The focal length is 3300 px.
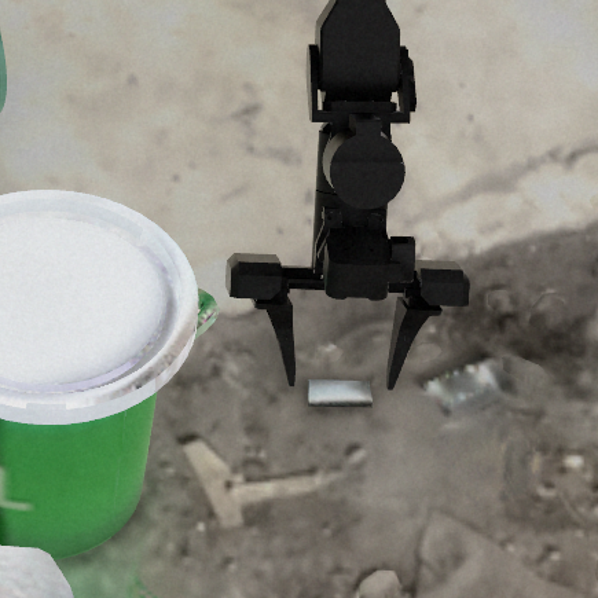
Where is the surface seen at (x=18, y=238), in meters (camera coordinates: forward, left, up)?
(2.416, 0.206, 0.044)

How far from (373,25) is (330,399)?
0.976ft

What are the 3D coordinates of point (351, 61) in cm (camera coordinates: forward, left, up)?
(253.1, -4.0, 18.2)

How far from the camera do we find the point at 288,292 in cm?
257.5

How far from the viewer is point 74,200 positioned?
7.999 feet

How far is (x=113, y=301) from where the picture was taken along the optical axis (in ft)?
7.807

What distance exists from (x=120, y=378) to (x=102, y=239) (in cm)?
13.3

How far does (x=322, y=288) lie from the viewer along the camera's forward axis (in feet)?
8.474

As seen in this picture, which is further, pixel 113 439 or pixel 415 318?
pixel 415 318

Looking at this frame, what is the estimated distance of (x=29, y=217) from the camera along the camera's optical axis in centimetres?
243.6

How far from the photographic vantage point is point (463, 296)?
8.425 ft

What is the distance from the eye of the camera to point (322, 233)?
2.547 meters

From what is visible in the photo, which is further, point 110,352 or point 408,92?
point 408,92

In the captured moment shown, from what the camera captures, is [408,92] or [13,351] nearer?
[13,351]

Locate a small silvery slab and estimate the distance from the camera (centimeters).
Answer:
[352, 389], 260.6 centimeters

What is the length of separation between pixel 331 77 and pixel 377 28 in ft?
0.168

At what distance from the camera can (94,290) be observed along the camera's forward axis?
2.385 m

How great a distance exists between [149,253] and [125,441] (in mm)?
140
